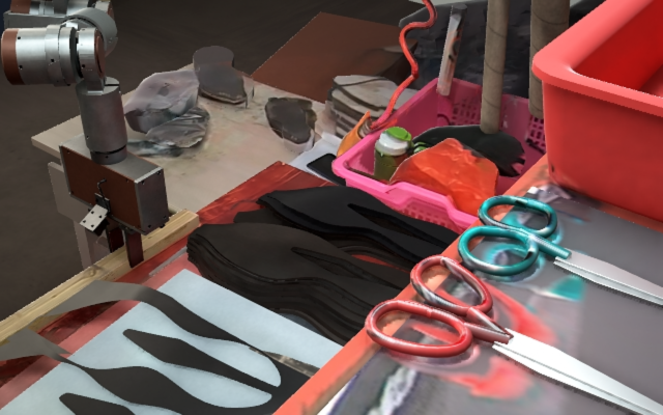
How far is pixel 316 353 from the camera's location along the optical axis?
35.21 inches

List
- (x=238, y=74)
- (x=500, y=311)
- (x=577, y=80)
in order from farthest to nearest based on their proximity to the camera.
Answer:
(x=238, y=74) > (x=577, y=80) > (x=500, y=311)

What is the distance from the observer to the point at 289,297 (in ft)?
3.298

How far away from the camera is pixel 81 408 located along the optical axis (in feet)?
2.680

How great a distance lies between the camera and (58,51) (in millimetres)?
870

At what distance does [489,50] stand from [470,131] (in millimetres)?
177

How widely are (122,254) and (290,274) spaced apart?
0.249 meters

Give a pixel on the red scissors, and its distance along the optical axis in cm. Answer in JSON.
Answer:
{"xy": [514, 347], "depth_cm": 41.1}

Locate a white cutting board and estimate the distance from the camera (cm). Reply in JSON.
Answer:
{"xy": [246, 360], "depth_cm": 88.2}

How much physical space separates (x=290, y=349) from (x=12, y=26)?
2.150ft

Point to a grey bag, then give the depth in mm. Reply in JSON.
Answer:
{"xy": [170, 101], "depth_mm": 1692}

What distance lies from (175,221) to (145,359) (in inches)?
11.96

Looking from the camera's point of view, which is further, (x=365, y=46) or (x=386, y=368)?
(x=365, y=46)

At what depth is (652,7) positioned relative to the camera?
638 millimetres

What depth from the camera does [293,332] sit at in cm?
92.1

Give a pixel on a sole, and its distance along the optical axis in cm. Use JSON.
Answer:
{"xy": [366, 312], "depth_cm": 97.2}

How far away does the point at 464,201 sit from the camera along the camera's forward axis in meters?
1.291

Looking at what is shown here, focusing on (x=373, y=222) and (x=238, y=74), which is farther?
(x=238, y=74)

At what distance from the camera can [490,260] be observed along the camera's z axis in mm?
479

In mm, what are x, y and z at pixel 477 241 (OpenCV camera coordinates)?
(95, 22, 499)

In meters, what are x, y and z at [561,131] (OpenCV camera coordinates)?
(0.157, -0.052, 0.519)
